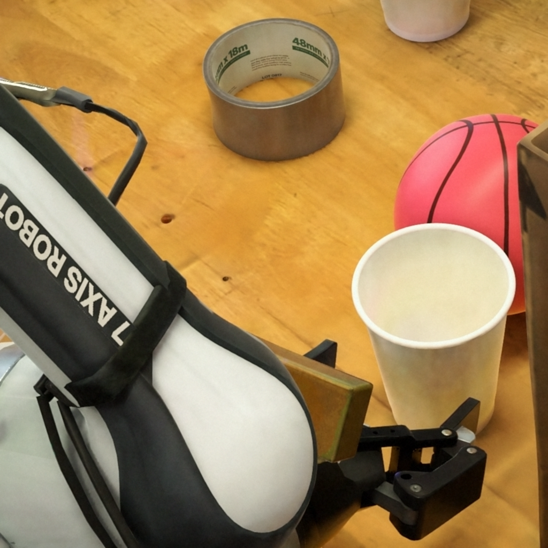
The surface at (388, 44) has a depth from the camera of 51 inches.
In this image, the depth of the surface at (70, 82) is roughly 52 inches.
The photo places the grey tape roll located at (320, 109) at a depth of 48 inches.
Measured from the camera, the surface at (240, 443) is 28 inches away.
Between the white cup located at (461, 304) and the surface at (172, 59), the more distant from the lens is the surface at (172, 59).
